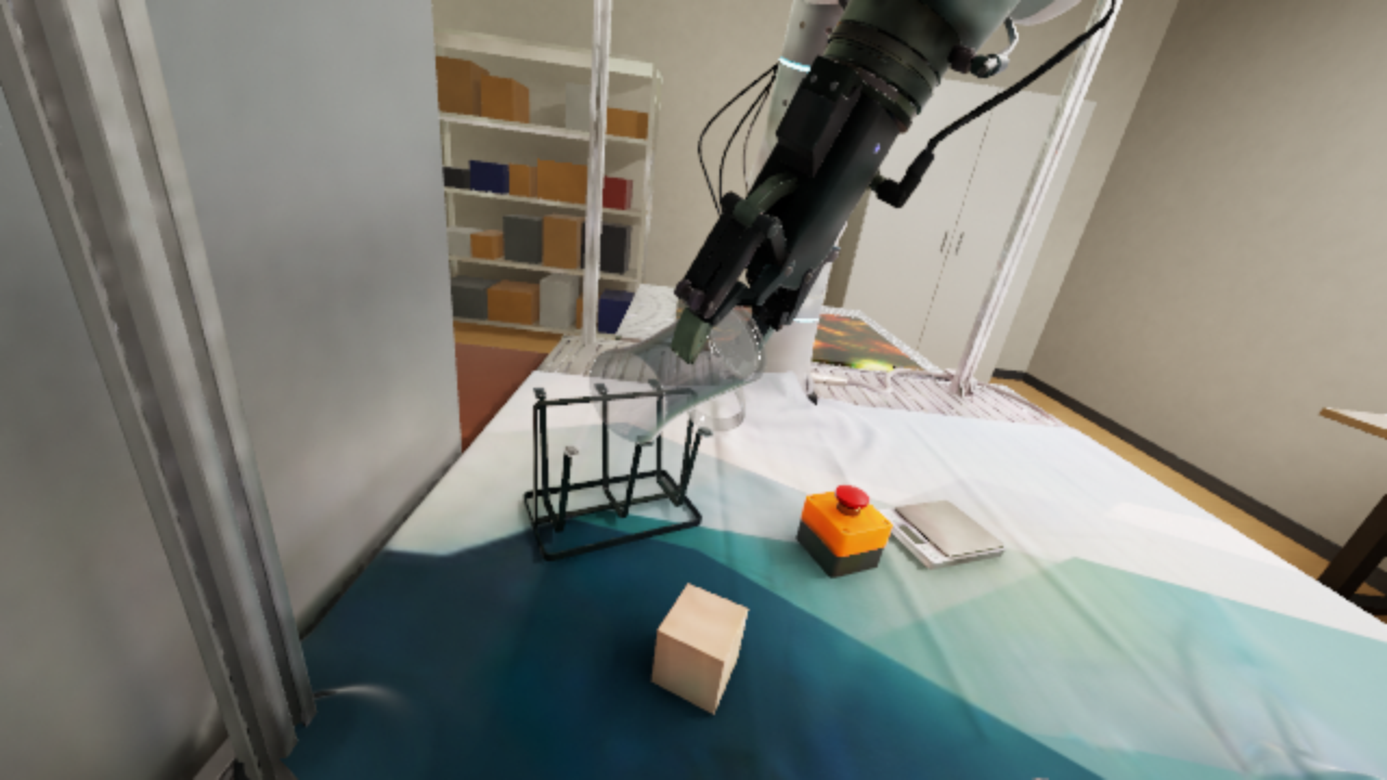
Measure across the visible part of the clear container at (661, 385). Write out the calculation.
True size ≈ 14.4 cm
Opposite edges: (594, 402), (767, 359)
Apparent size = √((767 − 594)² + (402 − 359)²) = 178 px
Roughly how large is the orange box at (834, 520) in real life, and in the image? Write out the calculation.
True size ≈ 11.0 cm
Opposite edges: (812, 494), (874, 567)
Apparent size = √((874 − 812)² + (567 − 494)²) = 96 px
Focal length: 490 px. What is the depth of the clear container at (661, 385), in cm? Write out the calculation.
Distance = focal length × true size / apparent size = 490 × 14.4 / 178 = 39.6 cm
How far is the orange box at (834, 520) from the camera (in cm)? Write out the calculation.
Distance = focal length × true size / apparent size = 490 × 11.0 / 96 = 56.1 cm
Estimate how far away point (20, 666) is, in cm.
24.5
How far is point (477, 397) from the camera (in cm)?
100.9
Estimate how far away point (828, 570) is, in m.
0.56
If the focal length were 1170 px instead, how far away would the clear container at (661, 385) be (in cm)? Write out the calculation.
Distance = focal length × true size / apparent size = 1170 × 14.4 / 178 = 94.7 cm
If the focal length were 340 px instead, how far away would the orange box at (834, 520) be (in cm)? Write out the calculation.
Distance = focal length × true size / apparent size = 340 × 11.0 / 96 = 39.0 cm
